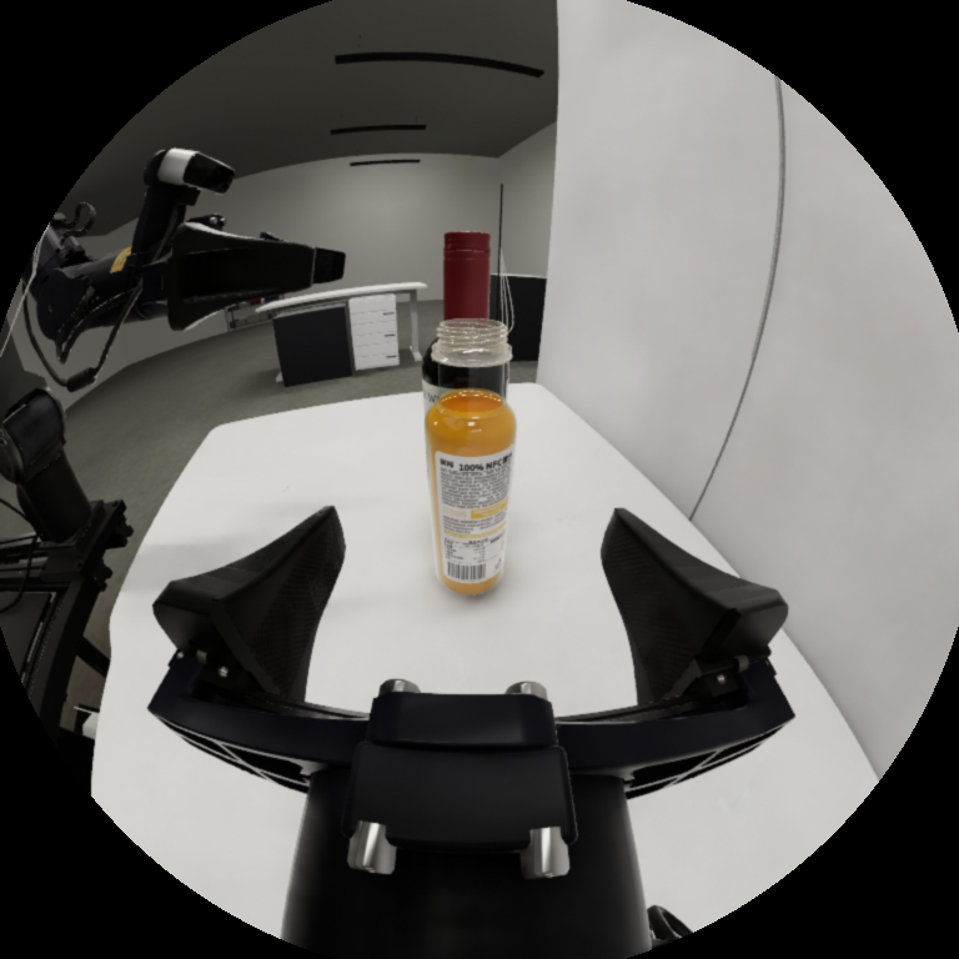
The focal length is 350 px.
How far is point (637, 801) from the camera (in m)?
0.120
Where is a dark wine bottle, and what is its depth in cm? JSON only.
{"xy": [457, 272], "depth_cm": 18.3}
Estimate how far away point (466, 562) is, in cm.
22.4
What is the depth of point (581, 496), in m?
0.349
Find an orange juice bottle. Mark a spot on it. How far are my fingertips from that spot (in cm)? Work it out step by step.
Where the fingertips would meet: at (473, 531), depth: about 12.4 cm
Orange juice bottle: at (471, 407), depth: about 16.9 cm
Ahead = object depth - fingertip depth = 16.9 - 12.4 = 4.5 cm
Right of the fingertips: about -0.2 cm
Down from the fingertips: about -5.4 cm
Total distance = sqrt(ahead^2 + right^2 + down^2) = sqrt(4.5^2 + (-0.2)^2 + (-5.4)^2) = 7.0 cm
